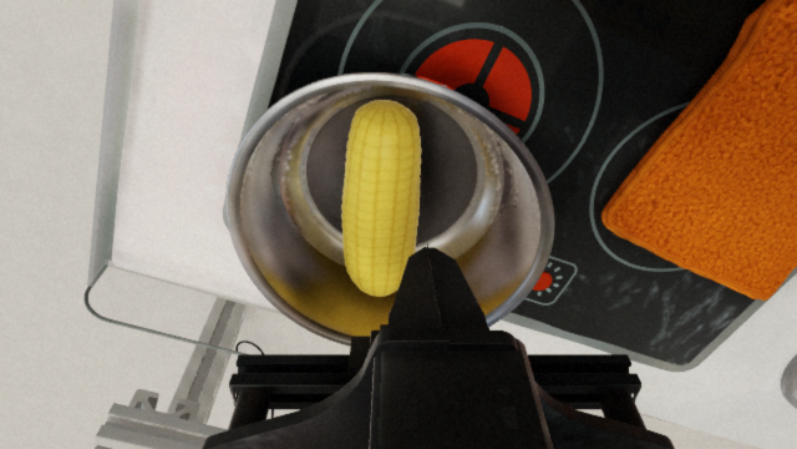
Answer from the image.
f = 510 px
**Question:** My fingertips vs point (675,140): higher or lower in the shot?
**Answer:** lower

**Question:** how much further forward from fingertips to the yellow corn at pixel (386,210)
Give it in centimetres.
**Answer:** roughly 3.7 cm

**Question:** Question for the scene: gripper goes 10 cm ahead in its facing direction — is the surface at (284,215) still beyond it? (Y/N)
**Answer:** N

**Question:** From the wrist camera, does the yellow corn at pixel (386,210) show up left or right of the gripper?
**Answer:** left

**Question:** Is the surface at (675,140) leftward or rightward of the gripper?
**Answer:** right

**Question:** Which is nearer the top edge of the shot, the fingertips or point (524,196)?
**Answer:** point (524,196)

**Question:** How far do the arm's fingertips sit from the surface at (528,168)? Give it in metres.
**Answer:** roughly 0.050 m

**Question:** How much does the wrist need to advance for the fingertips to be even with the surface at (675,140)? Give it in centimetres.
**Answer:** roughly 6.5 cm

